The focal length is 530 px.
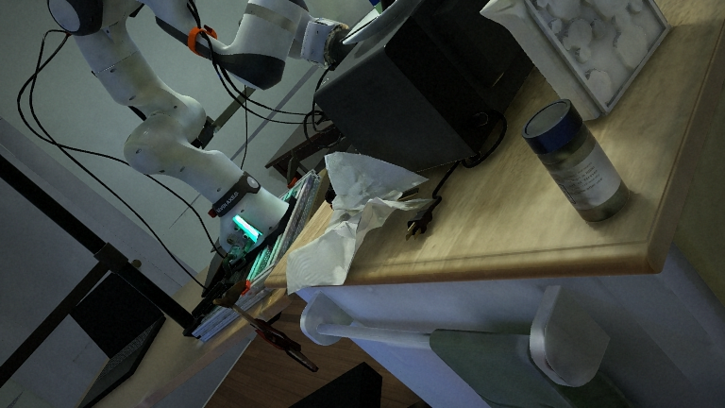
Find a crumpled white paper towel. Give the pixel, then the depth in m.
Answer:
(312, 263), 0.800 m

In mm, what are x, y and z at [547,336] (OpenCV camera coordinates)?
(178, 127, 504)

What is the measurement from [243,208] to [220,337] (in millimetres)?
307

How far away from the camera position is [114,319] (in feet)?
5.875

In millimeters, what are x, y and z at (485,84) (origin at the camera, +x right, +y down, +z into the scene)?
(167, -161, 710)

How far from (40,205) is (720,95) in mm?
1188

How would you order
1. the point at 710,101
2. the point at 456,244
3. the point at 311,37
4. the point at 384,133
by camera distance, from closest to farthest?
the point at 710,101, the point at 456,244, the point at 384,133, the point at 311,37

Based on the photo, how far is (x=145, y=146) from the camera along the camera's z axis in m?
1.151

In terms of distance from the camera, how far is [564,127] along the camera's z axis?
1.359 ft

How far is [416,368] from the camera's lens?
103.4 centimetres

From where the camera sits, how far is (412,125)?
28.35 inches

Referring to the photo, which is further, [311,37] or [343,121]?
[311,37]

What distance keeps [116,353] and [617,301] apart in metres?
1.791

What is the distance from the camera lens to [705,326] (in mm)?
459

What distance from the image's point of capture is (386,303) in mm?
838

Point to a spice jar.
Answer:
[600, 201]

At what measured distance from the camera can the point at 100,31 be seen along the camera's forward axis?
1096 mm

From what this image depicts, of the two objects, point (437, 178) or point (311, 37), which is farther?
point (311, 37)

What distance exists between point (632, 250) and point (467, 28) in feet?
1.246

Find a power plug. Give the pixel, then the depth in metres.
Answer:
(422,223), 0.678 metres
